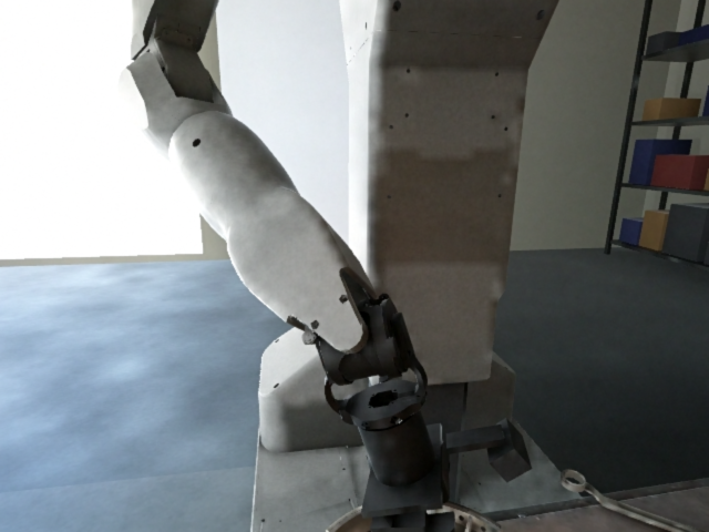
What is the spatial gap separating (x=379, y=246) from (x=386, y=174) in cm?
8.3

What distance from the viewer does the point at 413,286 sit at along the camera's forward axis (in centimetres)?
52.5

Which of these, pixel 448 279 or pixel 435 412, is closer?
pixel 448 279

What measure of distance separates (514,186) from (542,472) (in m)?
0.493

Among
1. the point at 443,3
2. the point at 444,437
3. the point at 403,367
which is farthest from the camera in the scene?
the point at 444,437

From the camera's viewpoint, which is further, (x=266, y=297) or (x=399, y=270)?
(x=399, y=270)

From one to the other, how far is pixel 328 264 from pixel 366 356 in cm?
7.9

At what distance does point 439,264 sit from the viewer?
52.3 centimetres

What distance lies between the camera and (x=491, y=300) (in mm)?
548

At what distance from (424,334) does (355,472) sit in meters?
0.316

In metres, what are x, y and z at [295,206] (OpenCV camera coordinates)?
(-0.053, -0.053, 0.381)

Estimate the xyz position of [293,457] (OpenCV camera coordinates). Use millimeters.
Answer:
(-106, 330, 739)

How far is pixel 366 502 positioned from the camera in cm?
35.1

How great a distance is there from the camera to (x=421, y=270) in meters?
0.521

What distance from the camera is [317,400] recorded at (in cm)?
73.3

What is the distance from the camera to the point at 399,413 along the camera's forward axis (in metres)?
0.343

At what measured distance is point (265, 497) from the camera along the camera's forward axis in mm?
654
